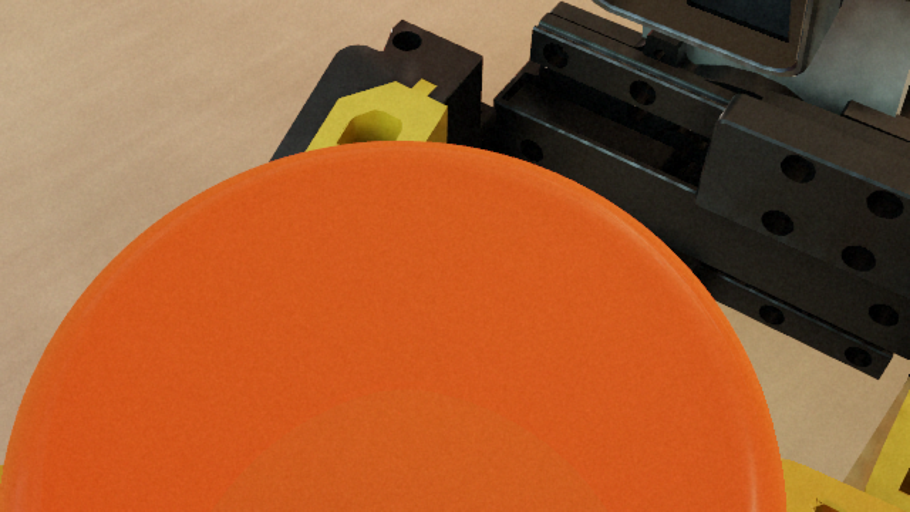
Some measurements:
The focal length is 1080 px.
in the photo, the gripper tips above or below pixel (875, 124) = below
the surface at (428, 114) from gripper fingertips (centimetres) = 11
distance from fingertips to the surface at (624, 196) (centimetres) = 14
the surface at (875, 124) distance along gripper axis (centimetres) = 10
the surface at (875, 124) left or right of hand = right
